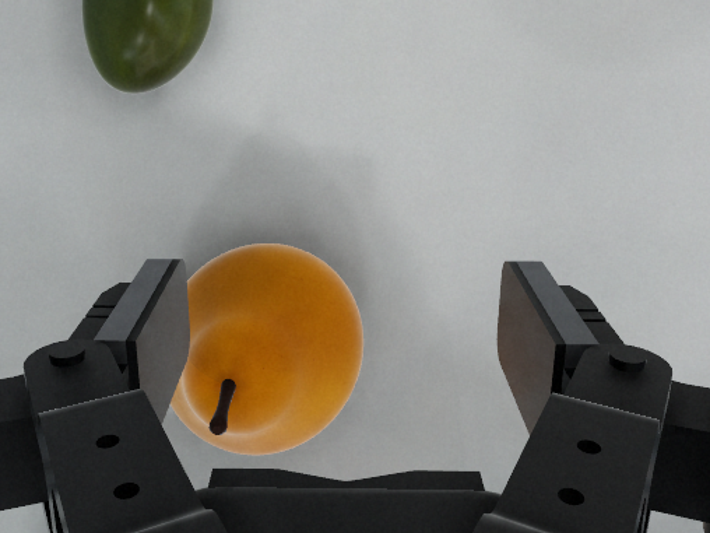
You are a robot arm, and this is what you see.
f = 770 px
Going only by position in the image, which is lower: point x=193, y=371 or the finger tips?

point x=193, y=371

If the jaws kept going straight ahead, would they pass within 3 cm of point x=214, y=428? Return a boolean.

false

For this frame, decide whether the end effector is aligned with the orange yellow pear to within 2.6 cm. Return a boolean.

false

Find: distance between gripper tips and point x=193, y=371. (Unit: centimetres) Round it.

7 cm

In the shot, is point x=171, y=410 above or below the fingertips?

below

